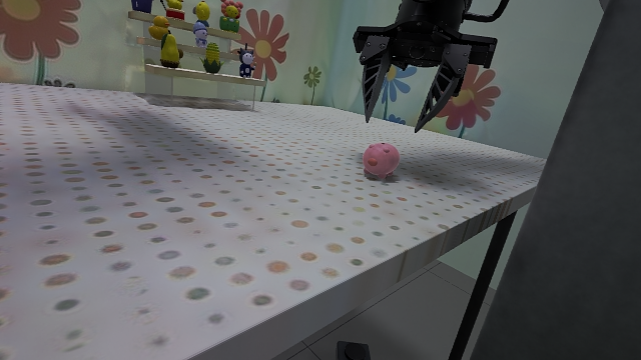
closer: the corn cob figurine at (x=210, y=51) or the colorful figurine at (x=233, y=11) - the corn cob figurine
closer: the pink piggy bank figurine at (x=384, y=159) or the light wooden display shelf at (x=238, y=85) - the pink piggy bank figurine
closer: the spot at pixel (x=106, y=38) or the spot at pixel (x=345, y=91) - the spot at pixel (x=106, y=38)
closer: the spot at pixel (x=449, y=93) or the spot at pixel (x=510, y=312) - the spot at pixel (x=510, y=312)
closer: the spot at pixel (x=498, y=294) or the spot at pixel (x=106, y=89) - the spot at pixel (x=498, y=294)
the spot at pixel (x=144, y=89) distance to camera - 0.624 metres
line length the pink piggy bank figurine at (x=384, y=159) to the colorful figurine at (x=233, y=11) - 0.546 metres
